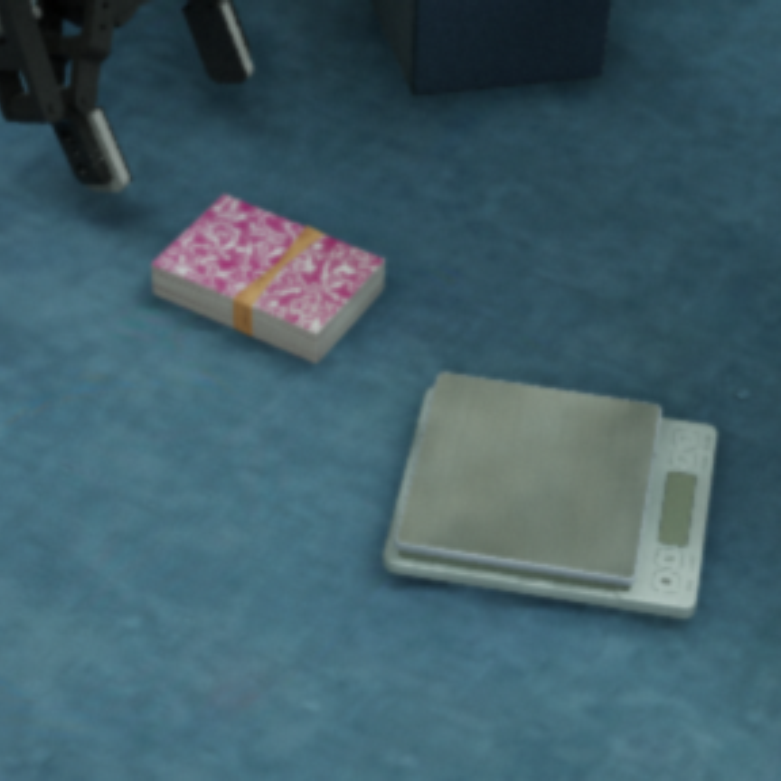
Input: How long does the pink card pack measure from end to end?
Output: 9.0 centimetres.
Input: Is the digital scale near <576, 484>'s width bigger than 20 centimetres? Reply YES or NO.
Output: NO.
Input: What depth would a depth sensor at the camera report for the pink card pack?
Output: 100.4 centimetres.
